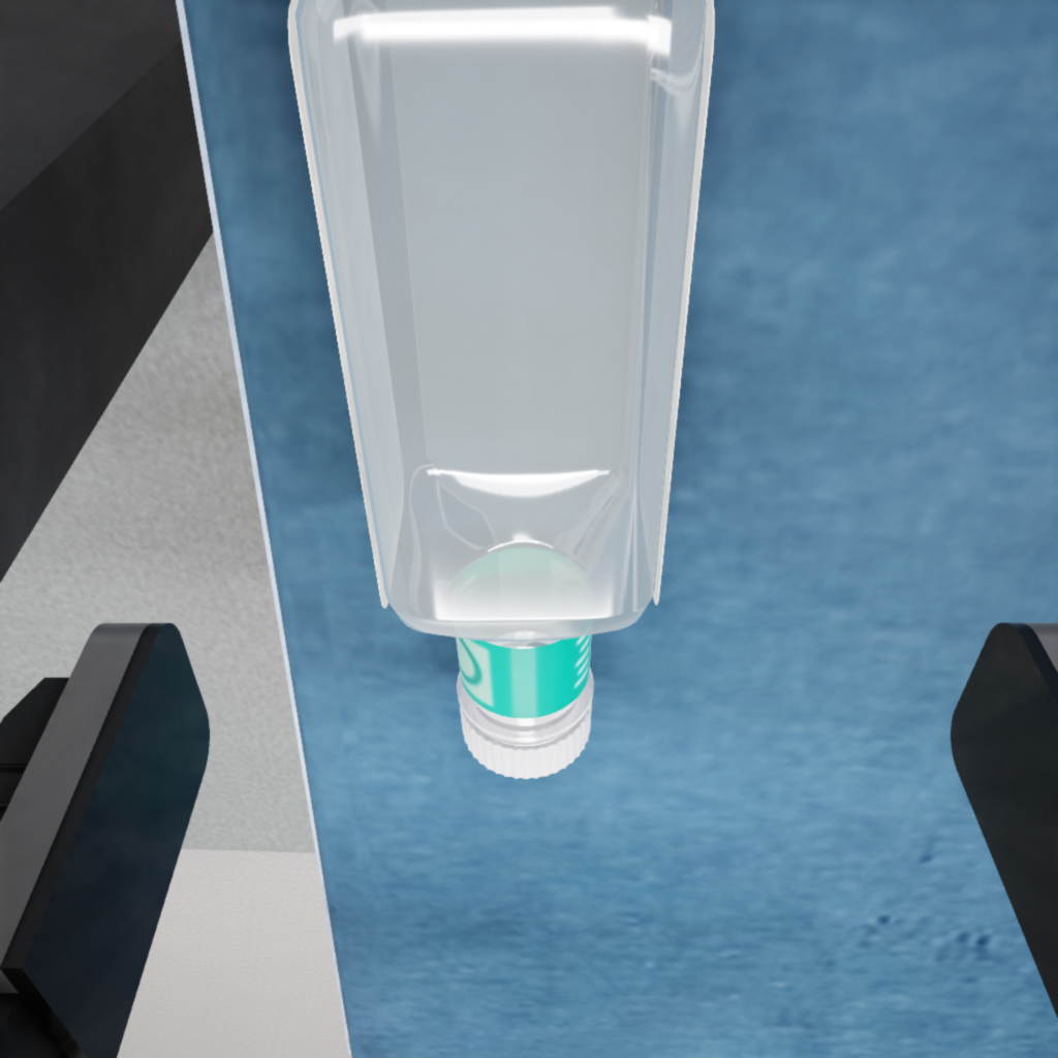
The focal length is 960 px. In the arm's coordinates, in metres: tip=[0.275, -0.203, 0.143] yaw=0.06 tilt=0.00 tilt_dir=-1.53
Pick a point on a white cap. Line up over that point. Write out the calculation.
White cap: at (511, 754)
Where the gripper would land: (564, 344)
Gap right in the image ≈ -0.011 m
Gap up in the image ≈ -0.130 m
Image right, in the arm's axes = (cos(yaw), sin(yaw)) = (cos(0.06), sin(0.06)) = (0.998, 0.060)
Image up, in the arm's axes = (-sin(yaw), cos(yaw)) = (-0.060, 0.998)
Move = gap right × image right + gap up × image up = -0.011 × (0.998, 0.060) + (-0.130) × (-0.060, 0.998) = (-0.003, -0.130) m
Goal = tip + move = (0.275, -0.203) + (-0.003, -0.130) = (0.272, -0.333) m
Length of the move = √((-0.003)² + (-0.130)²) = 0.130 m
Lined up already (within 0.02 m)? 0.130 ≥ 0.02, so no
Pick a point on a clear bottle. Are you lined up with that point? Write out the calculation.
Clear bottle: at (532, 497)
Where the gripper would land: (564, 344)
Gap right in the image ≈ -0.005 m
Gap up in the image ≈ -0.033 m
Image right, in the arm's axes = (cos(yaw), sin(yaw)) = (cos(0.06), sin(0.06)) = (0.998, 0.060)
Image up, in the arm's axes = (-sin(yaw), cos(yaw)) = (-0.060, 0.998)
Move = gap right × image right + gap up × image up = -0.005 × (0.998, 0.060) + (-0.033) × (-0.060, 0.998) = (-0.003, -0.033) m
Goal = tip + move = (0.275, -0.203) + (-0.003, -0.033) = (0.272, -0.236) m
Length of the move = √((-0.003)² + (-0.033)²) = 0.033 m
Lined up (within 0.02 m)? 0.033 ≥ 0.02, so no
